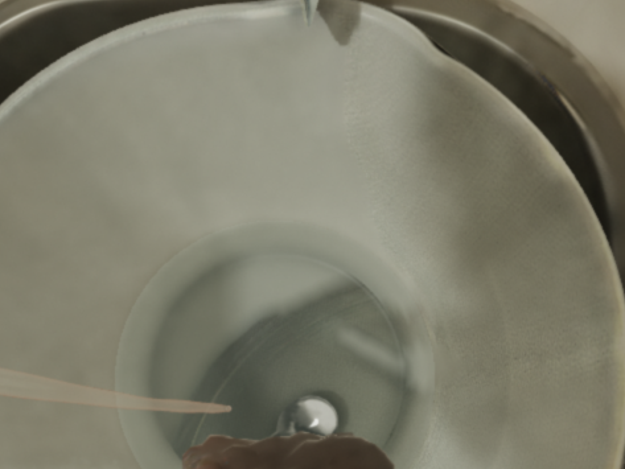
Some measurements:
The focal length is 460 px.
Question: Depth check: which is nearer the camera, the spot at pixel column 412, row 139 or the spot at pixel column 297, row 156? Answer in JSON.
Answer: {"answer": "spot at pixel column 412, row 139"}

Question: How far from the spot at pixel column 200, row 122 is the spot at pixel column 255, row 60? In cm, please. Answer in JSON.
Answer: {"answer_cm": 4.9}

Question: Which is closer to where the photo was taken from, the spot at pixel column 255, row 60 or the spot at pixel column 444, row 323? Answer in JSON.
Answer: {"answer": "spot at pixel column 255, row 60"}

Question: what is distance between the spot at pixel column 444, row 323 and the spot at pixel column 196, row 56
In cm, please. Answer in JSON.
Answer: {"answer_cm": 19.4}

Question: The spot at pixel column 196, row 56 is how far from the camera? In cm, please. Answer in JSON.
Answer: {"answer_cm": 18.3}

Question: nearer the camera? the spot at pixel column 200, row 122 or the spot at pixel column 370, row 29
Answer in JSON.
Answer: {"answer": "spot at pixel column 370, row 29"}

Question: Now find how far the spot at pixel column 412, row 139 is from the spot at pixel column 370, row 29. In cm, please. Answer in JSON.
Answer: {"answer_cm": 5.0}

